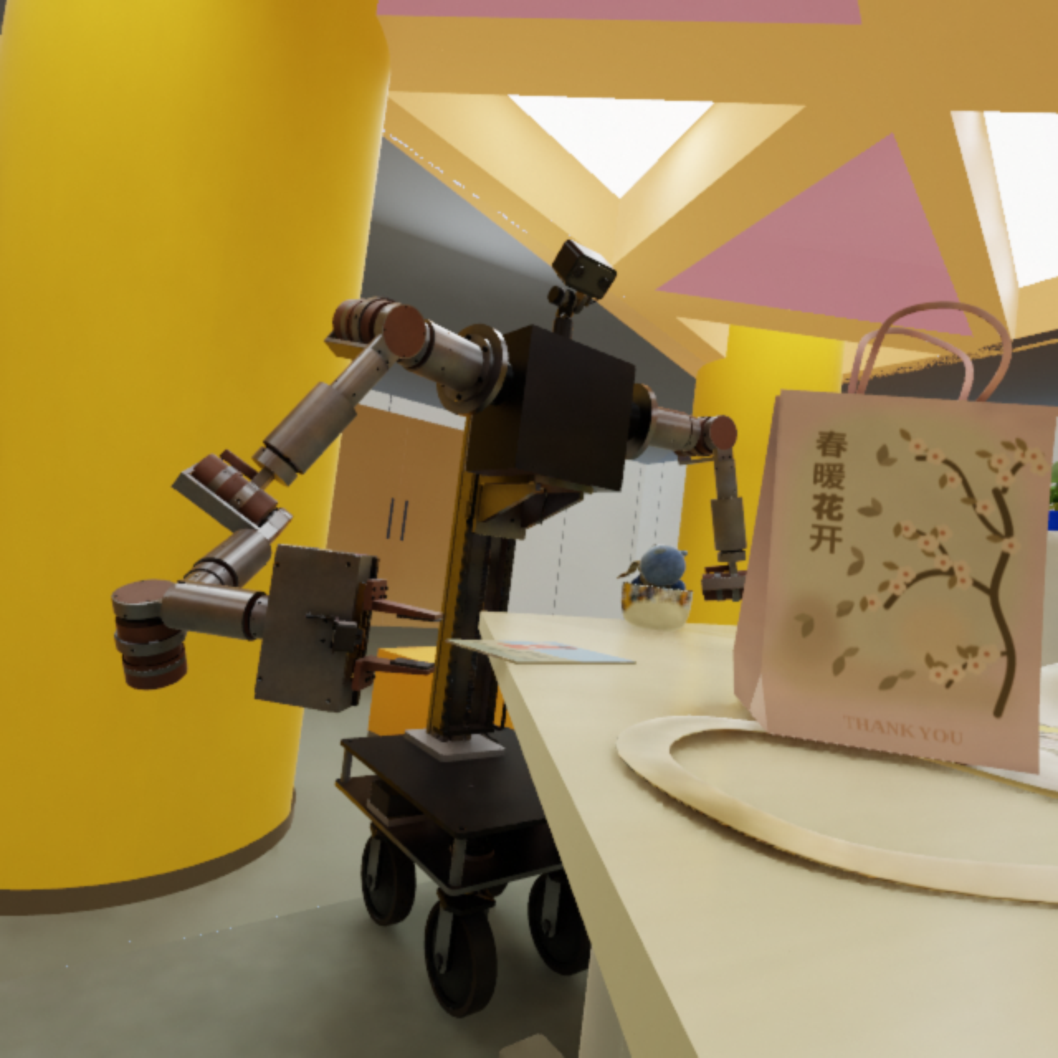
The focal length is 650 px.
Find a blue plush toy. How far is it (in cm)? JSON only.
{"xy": [670, 559], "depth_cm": 95.9}
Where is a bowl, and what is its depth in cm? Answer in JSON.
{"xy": [655, 615], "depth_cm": 96.7}
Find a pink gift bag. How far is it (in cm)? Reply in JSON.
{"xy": [949, 638], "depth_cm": 36.5}
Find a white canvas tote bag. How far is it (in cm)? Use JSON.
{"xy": [658, 766], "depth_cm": 27.3}
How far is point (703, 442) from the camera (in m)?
1.539
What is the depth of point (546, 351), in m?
1.245
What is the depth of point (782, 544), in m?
0.385
